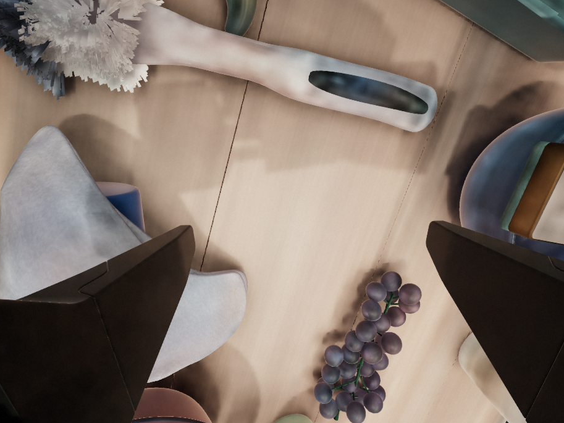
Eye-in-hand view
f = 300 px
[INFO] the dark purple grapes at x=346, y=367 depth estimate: 266 mm
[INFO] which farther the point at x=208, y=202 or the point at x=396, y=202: the point at x=396, y=202
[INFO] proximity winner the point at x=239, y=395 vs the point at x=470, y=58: the point at x=470, y=58
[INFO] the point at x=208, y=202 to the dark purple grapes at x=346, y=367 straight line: 190 mm
